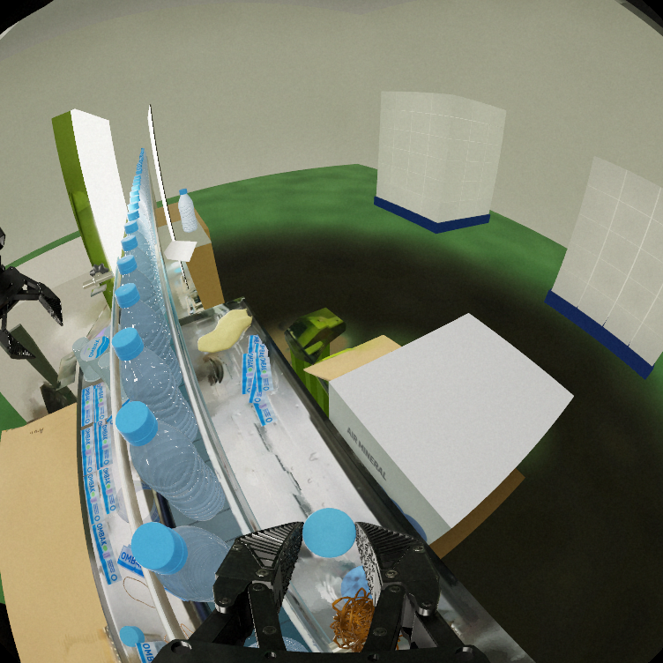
1. How far is the label near x=110, y=573 from me, looking through this camera?
approximately 10.9in
2. what depth is the yellow cloth near x=230, y=325 at
approximately 26.7in
3. Estimate how far from the lens the bottle near x=178, y=462 is.
approximately 9.1in
4. Guess how far the spot at pixel x=265, y=404 is from the lens.
approximately 21.1in
5. From this vantage point, how far off is the spot at pixel x=105, y=389?
approximately 21.4in
6. What distance separates the white carton box near x=450, y=410 from the camera?
approximately 15.6in
